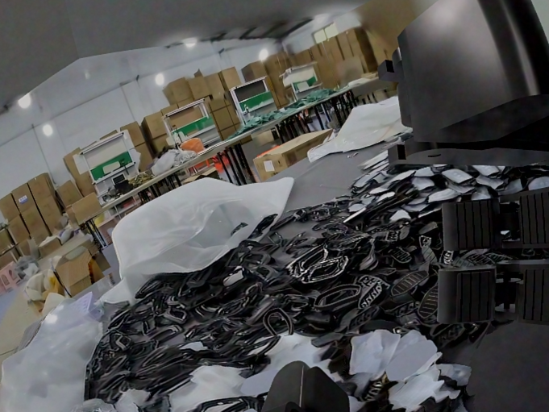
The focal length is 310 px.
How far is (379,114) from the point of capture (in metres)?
1.149

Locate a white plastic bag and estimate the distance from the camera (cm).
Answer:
[386,118], 110.1 cm

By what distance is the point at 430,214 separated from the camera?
0.430 meters

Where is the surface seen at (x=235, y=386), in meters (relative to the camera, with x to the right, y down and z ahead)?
(-0.047, 0.191, 0.296)

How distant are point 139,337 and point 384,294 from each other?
44.5cm

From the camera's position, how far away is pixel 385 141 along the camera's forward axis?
1050mm

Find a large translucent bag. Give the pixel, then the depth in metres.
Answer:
(54, 408), 0.303 metres

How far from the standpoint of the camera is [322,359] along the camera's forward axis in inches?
12.04

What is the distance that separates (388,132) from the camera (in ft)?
3.459

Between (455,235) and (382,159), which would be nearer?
(455,235)

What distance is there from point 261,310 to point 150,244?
0.362 m

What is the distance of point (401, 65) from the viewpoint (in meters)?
0.061

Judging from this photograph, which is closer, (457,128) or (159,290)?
(457,128)

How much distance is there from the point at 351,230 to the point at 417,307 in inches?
10.54

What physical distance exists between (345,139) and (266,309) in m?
0.919

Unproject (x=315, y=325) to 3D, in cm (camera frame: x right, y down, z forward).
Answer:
(4.6, 14.5, 35.9)

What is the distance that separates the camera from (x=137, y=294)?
61.7cm

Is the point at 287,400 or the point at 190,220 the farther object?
the point at 190,220

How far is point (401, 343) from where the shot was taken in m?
0.279
